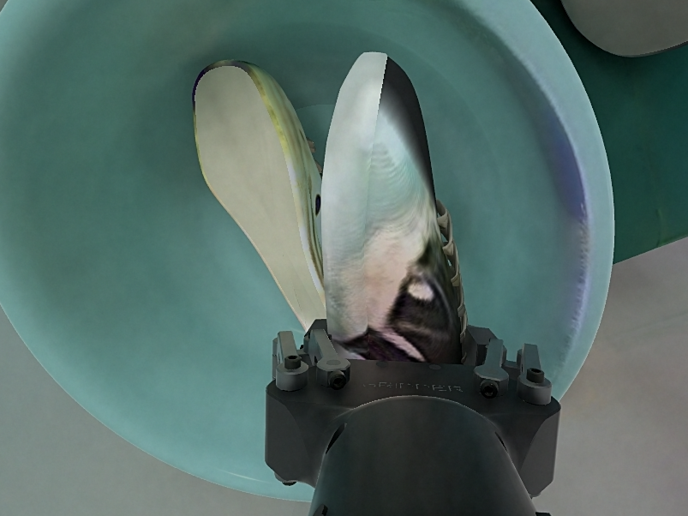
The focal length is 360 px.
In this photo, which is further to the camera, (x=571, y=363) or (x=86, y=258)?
(x=86, y=258)

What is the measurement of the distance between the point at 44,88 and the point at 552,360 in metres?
0.31

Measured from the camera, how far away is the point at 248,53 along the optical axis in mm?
268

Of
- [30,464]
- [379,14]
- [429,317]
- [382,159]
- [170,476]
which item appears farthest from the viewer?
[170,476]

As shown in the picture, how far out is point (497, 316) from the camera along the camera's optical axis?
10.75 inches

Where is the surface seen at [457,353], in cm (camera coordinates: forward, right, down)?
(17.6, 5.8, 4.7)

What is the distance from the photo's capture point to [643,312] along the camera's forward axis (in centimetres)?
49.0

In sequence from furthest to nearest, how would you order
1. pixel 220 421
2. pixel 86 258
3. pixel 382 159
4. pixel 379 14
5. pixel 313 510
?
pixel 220 421
pixel 86 258
pixel 379 14
pixel 382 159
pixel 313 510

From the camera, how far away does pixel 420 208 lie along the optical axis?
14.1 cm

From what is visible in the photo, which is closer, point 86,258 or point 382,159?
point 382,159

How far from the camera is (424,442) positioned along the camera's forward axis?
0.227 feet

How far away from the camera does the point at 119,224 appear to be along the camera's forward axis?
293mm

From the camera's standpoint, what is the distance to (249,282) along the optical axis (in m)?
0.39

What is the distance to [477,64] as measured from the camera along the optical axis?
171mm

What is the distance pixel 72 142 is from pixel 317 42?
0.555 ft

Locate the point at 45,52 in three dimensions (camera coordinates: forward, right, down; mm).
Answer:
(180, -135, -95)

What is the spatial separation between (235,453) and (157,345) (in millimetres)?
106

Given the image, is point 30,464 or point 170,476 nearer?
point 30,464

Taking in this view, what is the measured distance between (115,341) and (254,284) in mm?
130

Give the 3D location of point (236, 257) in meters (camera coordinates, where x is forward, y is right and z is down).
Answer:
(0.377, -0.104, -0.001)

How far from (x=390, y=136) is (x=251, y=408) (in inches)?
10.99

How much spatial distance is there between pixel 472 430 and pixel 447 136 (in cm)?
26.4

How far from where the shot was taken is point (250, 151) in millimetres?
258
